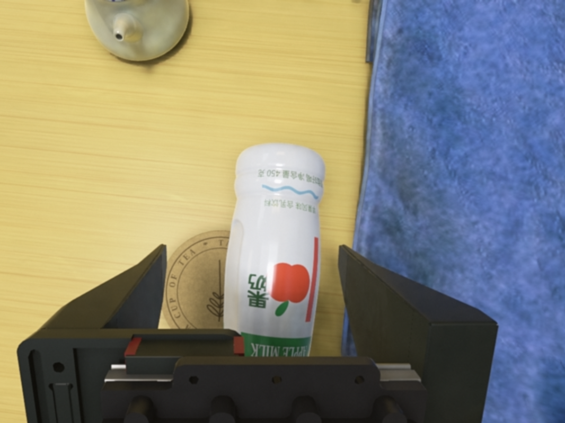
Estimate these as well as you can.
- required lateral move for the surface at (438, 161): right
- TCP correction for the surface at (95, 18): left: 11.7 centimetres and up: 15.4 centimetres
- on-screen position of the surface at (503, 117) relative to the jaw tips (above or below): above
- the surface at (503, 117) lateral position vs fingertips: right: 19.3 centimetres
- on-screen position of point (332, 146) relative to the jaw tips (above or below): above
